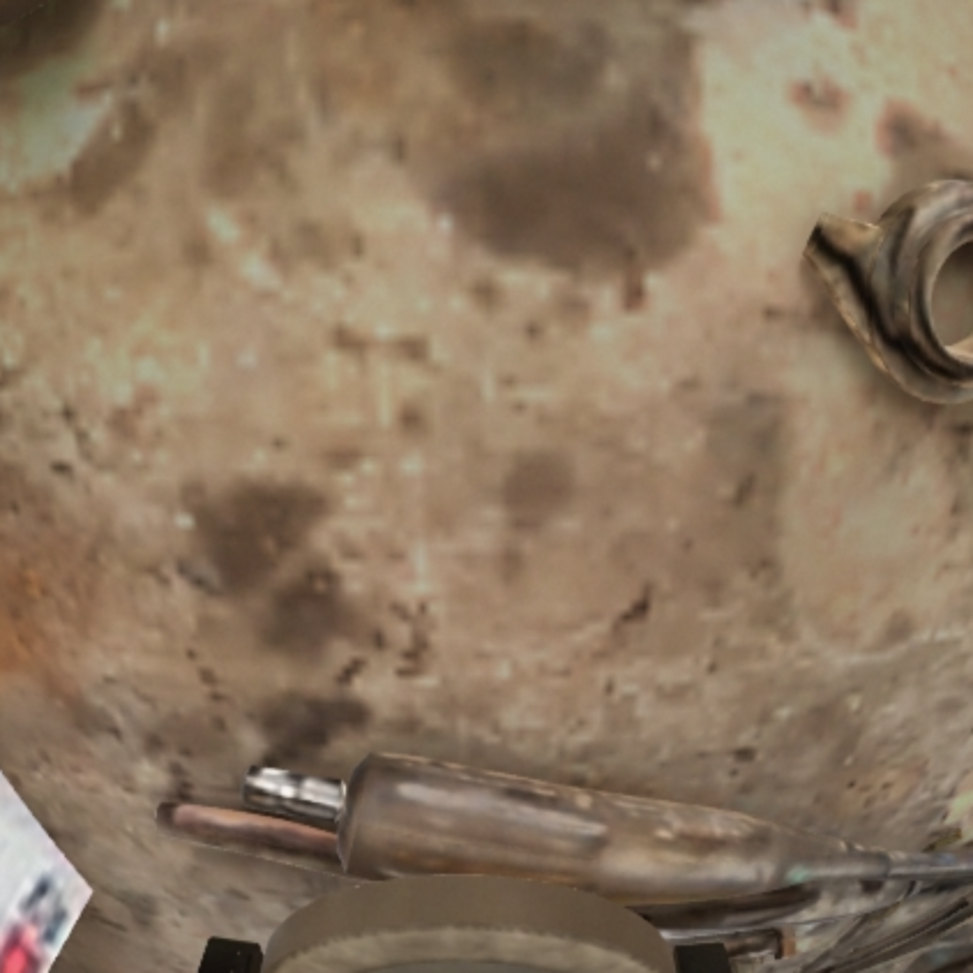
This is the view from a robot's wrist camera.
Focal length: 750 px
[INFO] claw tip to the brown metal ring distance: 135 mm
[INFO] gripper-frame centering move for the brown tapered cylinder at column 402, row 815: left: 16 mm / down: 25 mm
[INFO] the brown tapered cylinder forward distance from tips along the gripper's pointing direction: 54 mm
